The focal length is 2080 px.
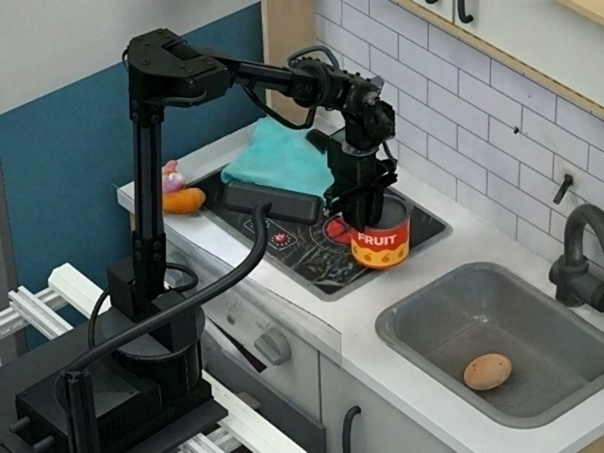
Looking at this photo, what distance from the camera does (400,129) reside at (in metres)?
2.44

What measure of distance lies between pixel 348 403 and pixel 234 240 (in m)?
0.25

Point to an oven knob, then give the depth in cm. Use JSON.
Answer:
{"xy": [281, 355], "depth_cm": 230.0}

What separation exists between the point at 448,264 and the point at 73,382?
65.1 cm

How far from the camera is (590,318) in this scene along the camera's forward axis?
224.5 cm

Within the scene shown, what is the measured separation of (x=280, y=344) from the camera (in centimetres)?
229.8

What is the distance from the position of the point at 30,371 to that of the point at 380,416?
37.6cm

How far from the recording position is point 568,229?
7.232 feet

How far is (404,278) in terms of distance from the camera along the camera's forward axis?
2.31 m

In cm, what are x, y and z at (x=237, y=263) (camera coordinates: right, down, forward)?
(-7.3, 4.1, 234.1)

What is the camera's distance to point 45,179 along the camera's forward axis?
2.43 metres

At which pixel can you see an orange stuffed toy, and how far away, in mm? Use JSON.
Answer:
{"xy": [175, 194], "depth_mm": 2400}

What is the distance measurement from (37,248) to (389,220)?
0.46 m

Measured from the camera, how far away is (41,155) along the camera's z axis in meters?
2.41

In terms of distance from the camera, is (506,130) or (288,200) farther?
(506,130)

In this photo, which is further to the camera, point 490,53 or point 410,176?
point 410,176

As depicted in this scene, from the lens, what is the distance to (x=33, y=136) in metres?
2.38

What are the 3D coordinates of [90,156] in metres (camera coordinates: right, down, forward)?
(-0.250, -0.083, 2.459)

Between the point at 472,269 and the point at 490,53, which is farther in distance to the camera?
the point at 472,269
